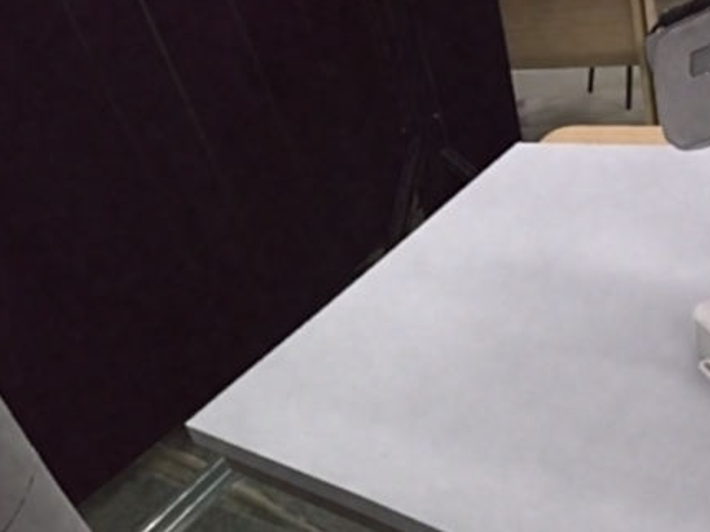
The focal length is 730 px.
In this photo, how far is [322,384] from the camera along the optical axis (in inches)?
21.51

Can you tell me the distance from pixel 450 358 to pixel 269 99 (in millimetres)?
1346

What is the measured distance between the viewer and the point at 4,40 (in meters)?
1.32

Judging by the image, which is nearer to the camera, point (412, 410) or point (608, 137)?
point (412, 410)

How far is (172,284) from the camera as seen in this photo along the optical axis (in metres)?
1.57

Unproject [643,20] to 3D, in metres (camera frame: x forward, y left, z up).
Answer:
(1.851, -0.767, 0.655)

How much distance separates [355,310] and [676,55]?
0.32 metres

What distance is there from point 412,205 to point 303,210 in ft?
0.90

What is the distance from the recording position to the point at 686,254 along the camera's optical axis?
0.55 m

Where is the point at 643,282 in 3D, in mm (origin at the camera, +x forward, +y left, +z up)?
(533, -217, -13)

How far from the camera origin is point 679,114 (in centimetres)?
42.9

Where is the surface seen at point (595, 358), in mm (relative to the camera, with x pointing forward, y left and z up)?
(477, -160, -62)

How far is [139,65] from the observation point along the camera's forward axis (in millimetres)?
1492

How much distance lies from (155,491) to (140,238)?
19.51 inches

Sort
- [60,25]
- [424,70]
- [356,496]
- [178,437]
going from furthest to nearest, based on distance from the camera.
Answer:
[424,70]
[178,437]
[60,25]
[356,496]

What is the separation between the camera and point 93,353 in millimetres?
1462

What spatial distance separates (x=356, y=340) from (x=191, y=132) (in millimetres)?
1135

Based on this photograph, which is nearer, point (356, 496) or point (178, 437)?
point (356, 496)

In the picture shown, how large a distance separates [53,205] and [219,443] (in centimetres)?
99.4

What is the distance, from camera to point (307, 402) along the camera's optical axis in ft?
1.75

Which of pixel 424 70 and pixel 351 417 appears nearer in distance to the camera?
pixel 351 417

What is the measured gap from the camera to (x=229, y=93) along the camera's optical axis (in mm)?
1688

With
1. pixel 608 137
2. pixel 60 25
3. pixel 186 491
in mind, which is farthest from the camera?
pixel 186 491
